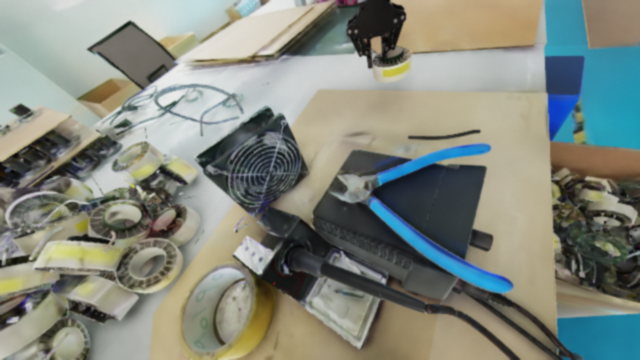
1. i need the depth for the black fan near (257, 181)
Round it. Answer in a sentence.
Looking through the camera, the black fan near (257, 181) is about 30 cm away.
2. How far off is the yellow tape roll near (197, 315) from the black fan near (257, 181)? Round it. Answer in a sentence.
The actual distance between the black fan near (257, 181) and the yellow tape roll near (197, 315) is close to 17 cm.
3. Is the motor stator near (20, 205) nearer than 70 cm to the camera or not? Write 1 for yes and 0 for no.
1
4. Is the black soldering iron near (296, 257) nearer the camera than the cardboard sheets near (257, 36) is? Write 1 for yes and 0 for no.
1
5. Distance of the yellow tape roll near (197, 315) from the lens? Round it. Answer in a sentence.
From where the picture was taken, the yellow tape roll near (197, 315) is about 23 cm away.
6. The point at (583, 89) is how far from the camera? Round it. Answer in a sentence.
The distance between the camera and the point at (583, 89) comes out to 121 cm.
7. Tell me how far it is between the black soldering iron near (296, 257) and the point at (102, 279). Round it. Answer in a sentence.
The black soldering iron near (296, 257) and the point at (102, 279) are 26 cm apart.
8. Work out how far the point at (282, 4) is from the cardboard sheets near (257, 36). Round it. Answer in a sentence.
A string stretched from the point at (282, 4) to the cardboard sheets near (257, 36) would measure 53 cm.
